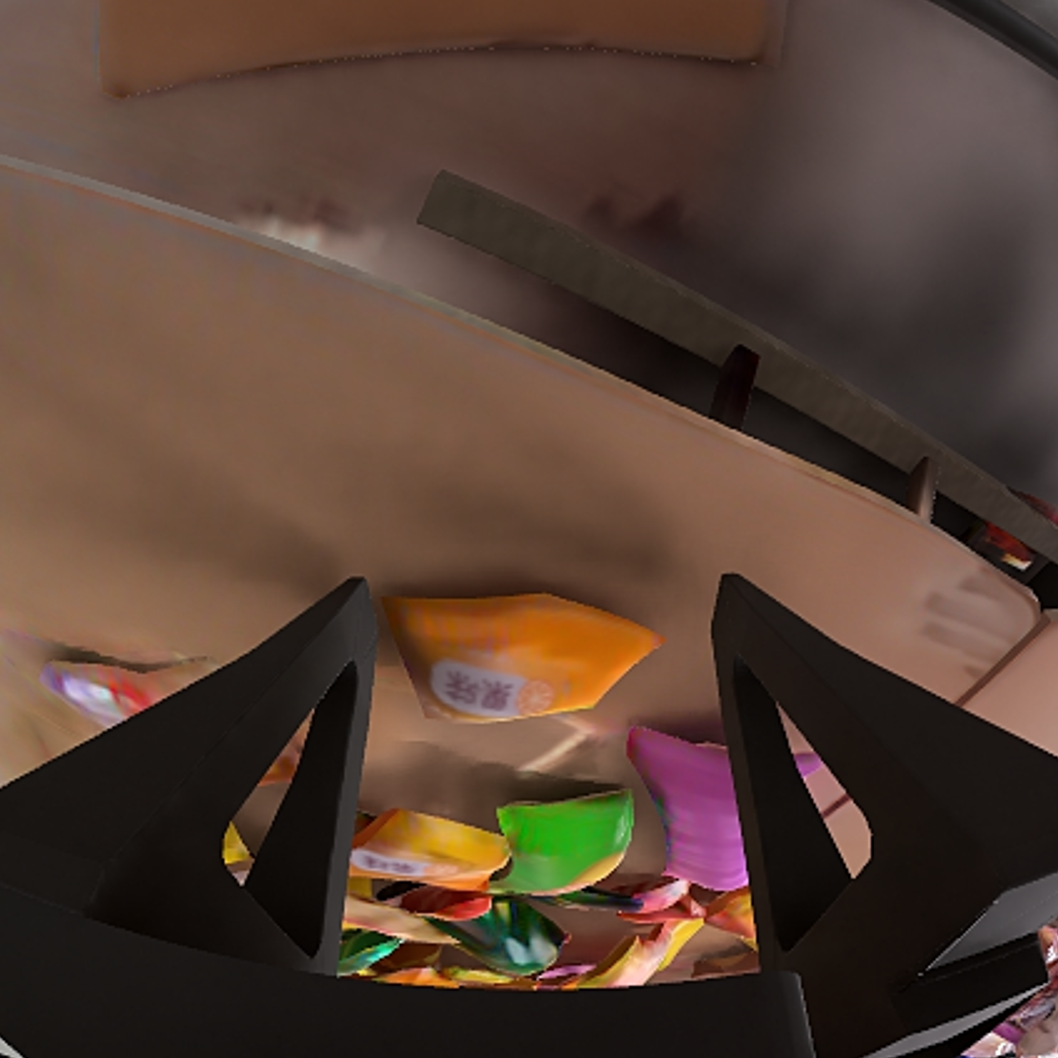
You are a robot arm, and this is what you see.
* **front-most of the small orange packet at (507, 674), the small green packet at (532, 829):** The small orange packet
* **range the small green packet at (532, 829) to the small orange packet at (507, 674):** 5.7 centimeters
